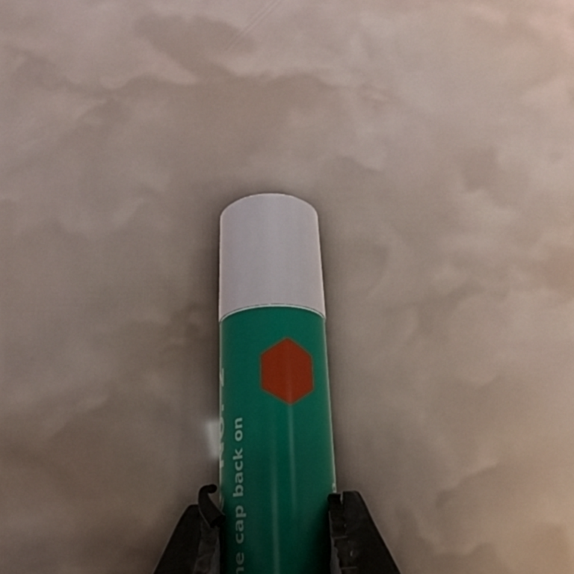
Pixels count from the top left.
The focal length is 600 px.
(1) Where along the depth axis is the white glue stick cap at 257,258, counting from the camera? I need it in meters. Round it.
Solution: 0.10 meters
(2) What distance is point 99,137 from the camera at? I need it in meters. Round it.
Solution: 0.13 meters
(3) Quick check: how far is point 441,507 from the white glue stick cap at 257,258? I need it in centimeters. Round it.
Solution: 6 centimeters
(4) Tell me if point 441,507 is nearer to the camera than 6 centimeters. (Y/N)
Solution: N
